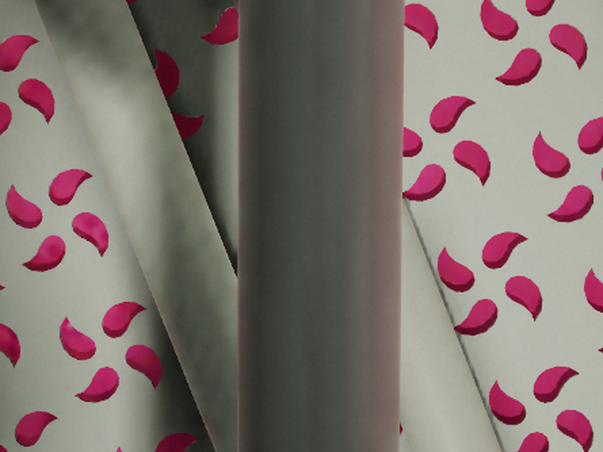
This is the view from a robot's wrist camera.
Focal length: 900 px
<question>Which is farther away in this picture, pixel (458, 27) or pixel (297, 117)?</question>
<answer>Pixel (458, 27) is the farther one.</answer>
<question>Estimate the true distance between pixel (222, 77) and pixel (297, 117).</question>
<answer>Just about 0.110 m.</answer>
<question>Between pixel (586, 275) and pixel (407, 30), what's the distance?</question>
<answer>Somewhere around 0.065 m.</answer>
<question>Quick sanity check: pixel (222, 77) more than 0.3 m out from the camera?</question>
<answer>No.</answer>
